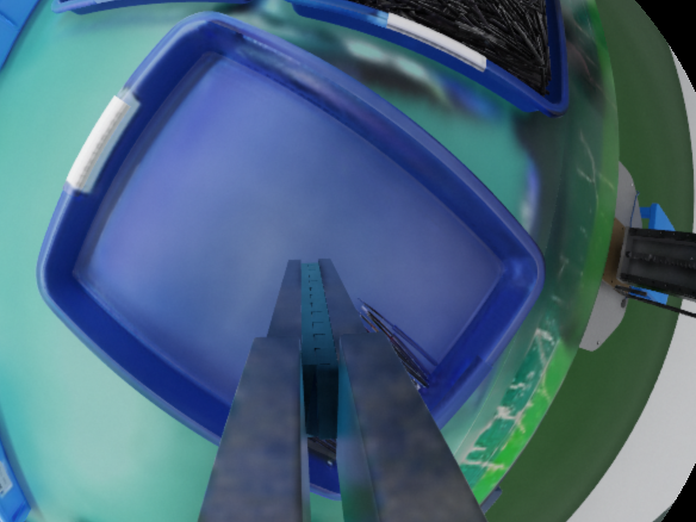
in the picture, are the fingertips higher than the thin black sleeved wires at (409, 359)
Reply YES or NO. YES
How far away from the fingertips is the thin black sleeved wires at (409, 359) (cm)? 7.9 cm
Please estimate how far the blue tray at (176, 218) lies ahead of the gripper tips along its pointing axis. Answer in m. 0.050 m
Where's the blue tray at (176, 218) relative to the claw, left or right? Left
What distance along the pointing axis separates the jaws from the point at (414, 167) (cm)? 4.6 cm
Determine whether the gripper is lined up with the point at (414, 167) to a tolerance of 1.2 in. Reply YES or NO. NO
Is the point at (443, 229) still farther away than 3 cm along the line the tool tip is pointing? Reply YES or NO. YES
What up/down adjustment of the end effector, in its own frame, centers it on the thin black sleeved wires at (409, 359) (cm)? Down by 5.3 cm
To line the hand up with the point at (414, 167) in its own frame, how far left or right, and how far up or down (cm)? Right by 4.7 cm, up by 3.7 cm
